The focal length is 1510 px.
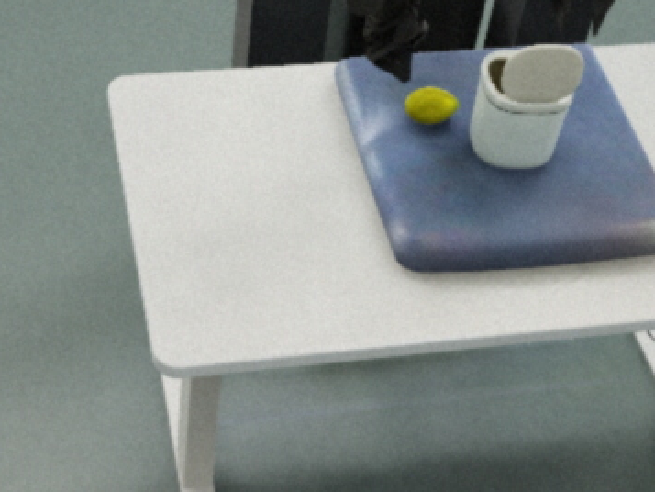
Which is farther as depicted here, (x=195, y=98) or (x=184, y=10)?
(x=184, y=10)

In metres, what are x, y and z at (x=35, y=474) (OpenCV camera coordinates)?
(-0.520, 0.407, 2.674)

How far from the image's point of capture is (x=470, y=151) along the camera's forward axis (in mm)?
2262

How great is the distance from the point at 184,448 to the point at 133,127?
0.611 meters

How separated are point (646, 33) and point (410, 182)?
5.673 feet

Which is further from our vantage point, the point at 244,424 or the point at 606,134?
the point at 244,424

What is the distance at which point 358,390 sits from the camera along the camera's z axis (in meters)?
2.883

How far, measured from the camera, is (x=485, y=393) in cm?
291.0

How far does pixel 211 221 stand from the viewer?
2190mm

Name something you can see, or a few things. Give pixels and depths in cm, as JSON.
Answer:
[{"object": "white trash bin", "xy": [529, 105], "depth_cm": 214.6}, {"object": "yellow lemon", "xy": [426, 112], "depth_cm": 225.7}]

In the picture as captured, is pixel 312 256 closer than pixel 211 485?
Yes

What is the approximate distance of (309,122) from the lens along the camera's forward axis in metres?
2.359

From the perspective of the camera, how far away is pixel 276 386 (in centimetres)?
286.7

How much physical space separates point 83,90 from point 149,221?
4.179 ft

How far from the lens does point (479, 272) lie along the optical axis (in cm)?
217.8

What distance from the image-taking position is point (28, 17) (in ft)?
11.584

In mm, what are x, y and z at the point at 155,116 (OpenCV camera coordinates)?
(-267, -200, 2330)

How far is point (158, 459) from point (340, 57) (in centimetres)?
82.5
